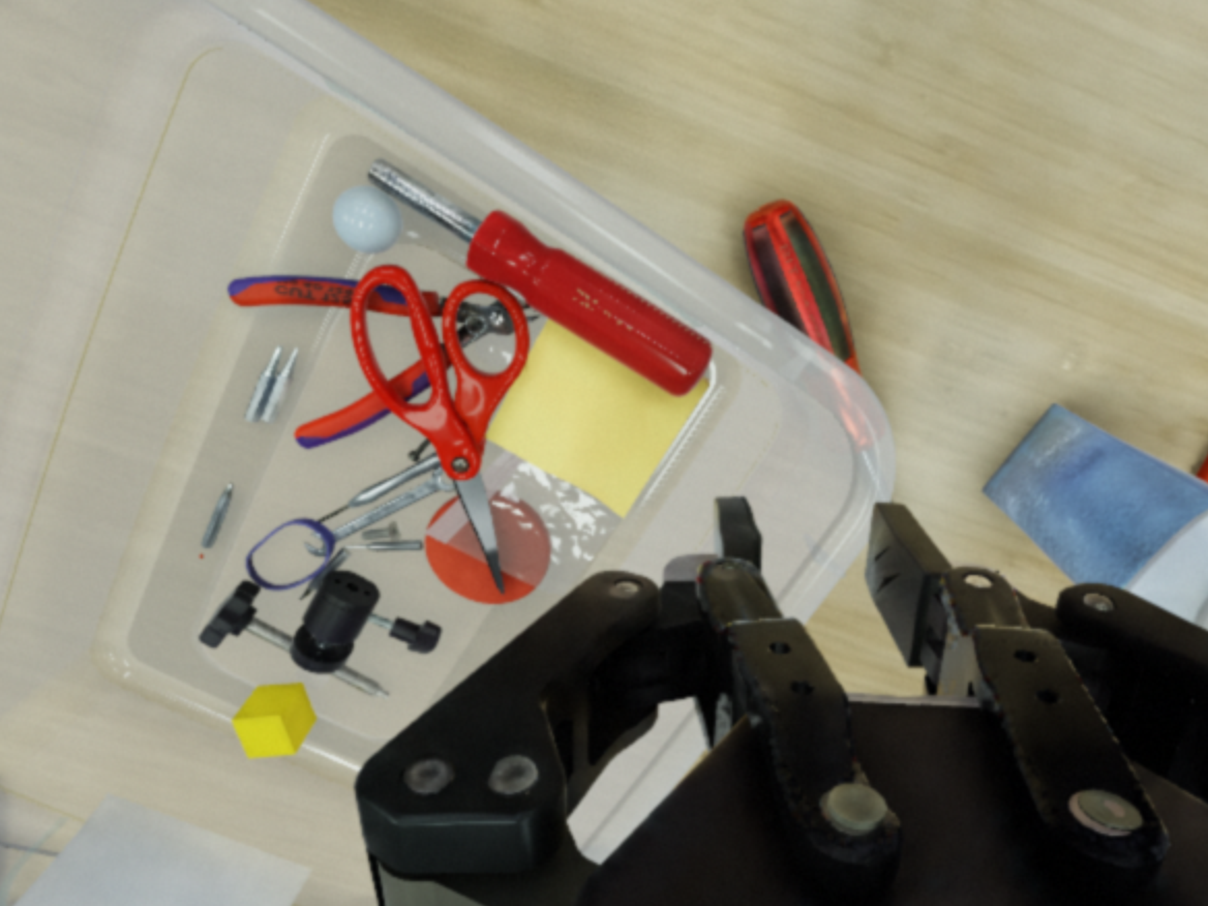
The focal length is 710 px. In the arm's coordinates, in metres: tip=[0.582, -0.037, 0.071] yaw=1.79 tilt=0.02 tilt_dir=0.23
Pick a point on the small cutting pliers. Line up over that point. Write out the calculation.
Small cutting pliers: at (300, 294)
Spot straight below the gripper: (755, 389)
Gap right in the image ≈ -0.195 m
Gap up in the image ≈ 0.031 m
Image right, in the arm's axes = (cos(yaw), sin(yaw)) = (cos(1.79), sin(1.79)) = (-0.217, 0.976)
Image up, in the arm's axes = (-sin(yaw), cos(yaw)) = (-0.976, -0.217)
Move = gap right × image right + gap up × image up = -0.195 × (-0.217, 0.976) + 0.031 × (-0.976, -0.217) = (0.012, -0.197) m
New position = tip + move = (0.582, -0.037) + (0.012, -0.197) = (0.594, -0.234) m
Length of the move = √(0.012² + (-0.197)²) = 0.197 m
Lined up already (within 0.02 m)? 0.197 ≥ 0.02, so no
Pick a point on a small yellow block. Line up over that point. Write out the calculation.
Small yellow block: at (263, 718)
Spot straight below the gripper: (755, 389)
Gap right in the image ≈ -0.245 m
Gap up in the image ≈ -0.185 m
Image right, in the arm's axes = (cos(yaw), sin(yaw)) = (cos(1.79), sin(1.79)) = (-0.217, 0.976)
Image up, in the arm's axes = (-sin(yaw), cos(yaw)) = (-0.976, -0.217)
Move = gap right × image right + gap up × image up = -0.245 × (-0.217, 0.976) + (-0.185) × (-0.976, -0.217) = (0.234, -0.199) m
New position = tip + move = (0.582, -0.037) + (0.234, -0.199) = (0.816, -0.236) m
Length of the move = √(0.234² + (-0.199)²) = 0.307 m
Lined up already (within 0.02 m)? 0.307 ≥ 0.02, so no
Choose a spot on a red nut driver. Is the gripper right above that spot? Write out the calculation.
Red nut driver: at (520, 272)
Spot straight below the gripper: (755, 389)
Gap right in the image ≈ -0.097 m
Gap up in the image ≈ 0.045 m
Image right, in the arm's axes = (cos(yaw), sin(yaw)) = (cos(1.79), sin(1.79)) = (-0.217, 0.976)
Image up, in the arm's axes = (-sin(yaw), cos(yaw)) = (-0.976, -0.217)
Move = gap right × image right + gap up × image up = -0.097 × (-0.217, 0.976) + 0.045 × (-0.976, -0.217) = (-0.023, -0.104) m
New position = tip + move = (0.582, -0.037) + (-0.023, -0.104) = (0.559, -0.141) m
Length of the move = √((-0.023)² + (-0.104)²) = 0.107 m
Lined up (within 0.02 m)? 0.107 ≥ 0.02, so no
